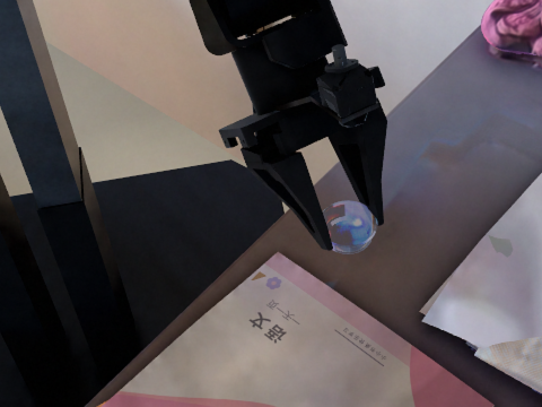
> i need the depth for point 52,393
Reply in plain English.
In camera coordinates, point 52,393 has a depth of 1.34 m.
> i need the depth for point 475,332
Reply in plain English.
In camera coordinates, point 475,332 has a depth of 0.75 m.
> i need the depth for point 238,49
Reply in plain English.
In camera coordinates, point 238,49 has a depth of 0.66 m.
